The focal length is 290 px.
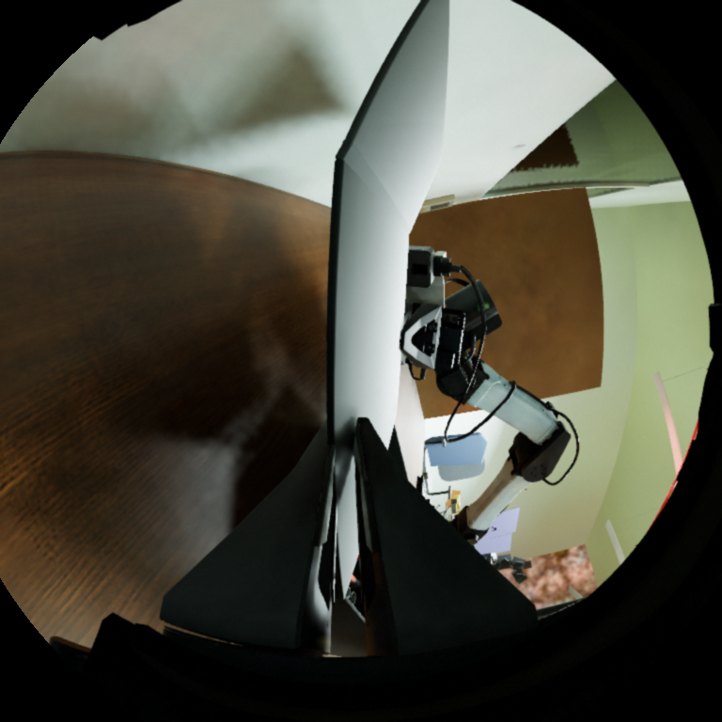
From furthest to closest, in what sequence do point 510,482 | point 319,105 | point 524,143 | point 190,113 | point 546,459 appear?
point 510,482
point 546,459
point 524,143
point 319,105
point 190,113

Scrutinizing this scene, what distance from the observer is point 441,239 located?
2.861 feet

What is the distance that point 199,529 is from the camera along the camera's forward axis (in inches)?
5.28

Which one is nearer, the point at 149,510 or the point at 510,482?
the point at 149,510

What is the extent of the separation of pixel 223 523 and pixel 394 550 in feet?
0.54

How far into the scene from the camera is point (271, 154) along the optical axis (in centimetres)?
20.6

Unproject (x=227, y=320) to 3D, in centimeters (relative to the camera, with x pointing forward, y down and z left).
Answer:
(20.1, -3.1, 10.0)

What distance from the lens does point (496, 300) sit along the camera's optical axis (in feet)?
2.98

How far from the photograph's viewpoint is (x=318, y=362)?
1.108 ft

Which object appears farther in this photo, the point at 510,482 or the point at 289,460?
the point at 510,482

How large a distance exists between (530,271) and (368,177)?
98.5 cm

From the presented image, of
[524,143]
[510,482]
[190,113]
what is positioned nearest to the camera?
[190,113]

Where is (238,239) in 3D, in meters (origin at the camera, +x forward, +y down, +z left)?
(0.224, -0.107, 0.108)

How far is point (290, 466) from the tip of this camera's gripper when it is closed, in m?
0.17

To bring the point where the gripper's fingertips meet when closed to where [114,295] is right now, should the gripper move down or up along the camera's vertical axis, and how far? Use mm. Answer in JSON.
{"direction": "up", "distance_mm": 60}

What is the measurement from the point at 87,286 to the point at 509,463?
0.64 meters

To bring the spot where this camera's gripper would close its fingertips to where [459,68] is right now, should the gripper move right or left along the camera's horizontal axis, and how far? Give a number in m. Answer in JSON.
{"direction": "right", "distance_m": 0.072}

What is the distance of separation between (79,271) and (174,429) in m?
0.10

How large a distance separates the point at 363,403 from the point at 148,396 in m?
0.12

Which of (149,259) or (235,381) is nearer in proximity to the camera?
(149,259)

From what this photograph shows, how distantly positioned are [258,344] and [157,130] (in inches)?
7.26

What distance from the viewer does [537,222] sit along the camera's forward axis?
0.76 metres

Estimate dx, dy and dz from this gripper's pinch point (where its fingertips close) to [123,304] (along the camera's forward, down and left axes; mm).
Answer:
(15, -56, 122)

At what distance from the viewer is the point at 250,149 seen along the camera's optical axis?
0.18 metres

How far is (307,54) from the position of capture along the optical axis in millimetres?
90

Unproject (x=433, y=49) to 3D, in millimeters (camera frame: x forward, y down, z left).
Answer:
(52, -100, -23)

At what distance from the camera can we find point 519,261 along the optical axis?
2.731ft
